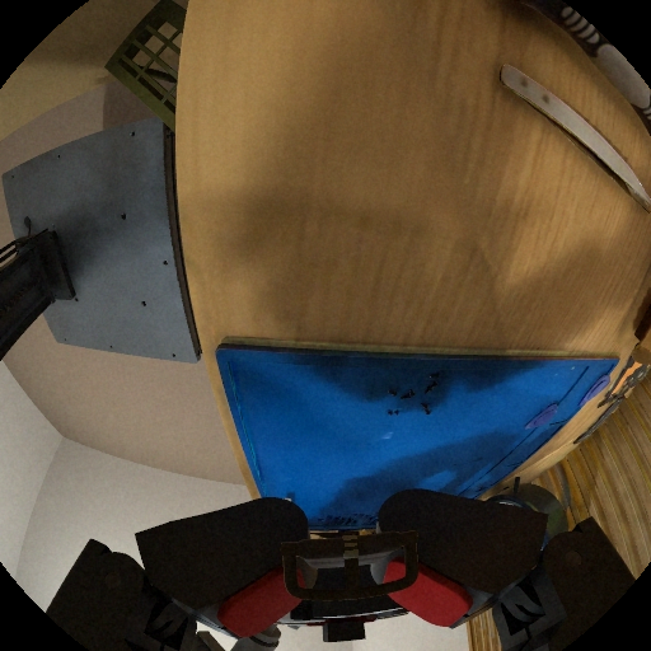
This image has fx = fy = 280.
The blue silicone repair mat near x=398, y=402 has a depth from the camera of 110 mm.
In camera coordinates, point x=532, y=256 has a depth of 71 mm.
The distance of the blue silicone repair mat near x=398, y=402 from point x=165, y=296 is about 510 mm.
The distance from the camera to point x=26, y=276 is 338 mm.
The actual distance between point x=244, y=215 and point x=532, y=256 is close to 88 mm.
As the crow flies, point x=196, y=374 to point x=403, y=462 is 1258 mm.
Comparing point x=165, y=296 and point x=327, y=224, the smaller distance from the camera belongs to point x=327, y=224.
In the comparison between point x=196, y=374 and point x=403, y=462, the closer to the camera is point x=403, y=462.
